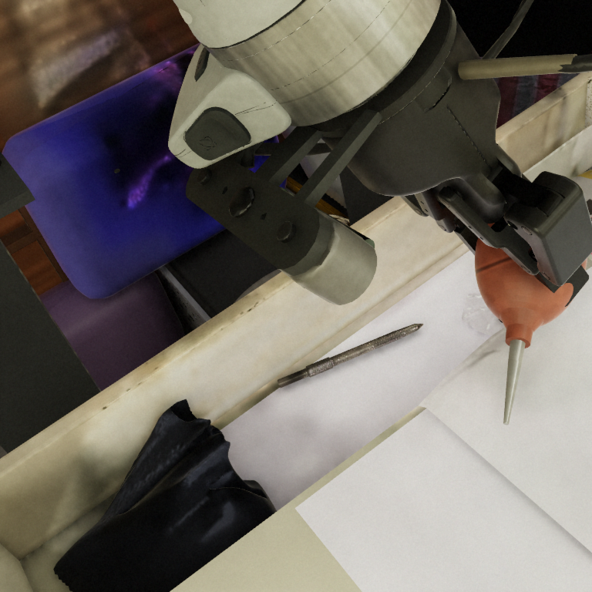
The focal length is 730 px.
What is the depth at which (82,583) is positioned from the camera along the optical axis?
1.909 feet

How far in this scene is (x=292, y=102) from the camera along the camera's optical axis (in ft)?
0.92

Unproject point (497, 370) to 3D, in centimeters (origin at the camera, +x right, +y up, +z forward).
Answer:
(12.0, -4.4, 43.2)

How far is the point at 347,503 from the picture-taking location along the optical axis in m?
0.40

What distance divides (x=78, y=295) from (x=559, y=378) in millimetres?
1160

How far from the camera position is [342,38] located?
25.6 centimetres

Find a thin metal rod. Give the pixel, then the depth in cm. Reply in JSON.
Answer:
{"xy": [377, 341], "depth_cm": 69.1}

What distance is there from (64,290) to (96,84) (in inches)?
15.87

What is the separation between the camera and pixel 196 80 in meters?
0.32

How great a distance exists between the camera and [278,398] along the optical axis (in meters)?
0.68

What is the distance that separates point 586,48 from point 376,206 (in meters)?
0.71

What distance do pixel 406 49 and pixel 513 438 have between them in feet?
0.75

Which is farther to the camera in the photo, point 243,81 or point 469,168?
point 469,168

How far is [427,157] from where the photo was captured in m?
0.30

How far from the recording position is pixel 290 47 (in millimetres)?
257

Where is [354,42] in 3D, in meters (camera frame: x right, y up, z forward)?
(0.021, 0.090, 0.258)

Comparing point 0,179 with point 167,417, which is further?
point 0,179

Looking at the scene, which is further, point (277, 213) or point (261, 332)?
point (261, 332)

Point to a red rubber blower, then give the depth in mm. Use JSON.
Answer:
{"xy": [528, 304], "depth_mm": 385}
